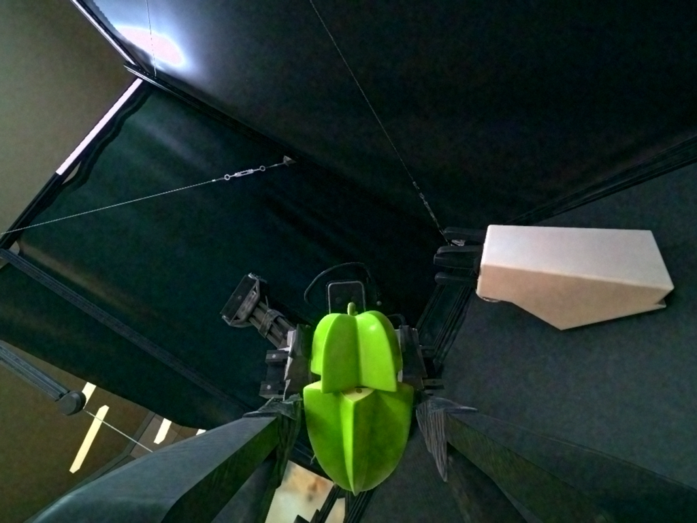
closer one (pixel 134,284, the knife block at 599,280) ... the knife block at 599,280
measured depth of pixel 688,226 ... 21.4 cm
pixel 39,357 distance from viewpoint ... 70.7 cm
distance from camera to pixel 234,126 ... 73.9 cm
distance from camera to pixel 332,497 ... 61.8 cm
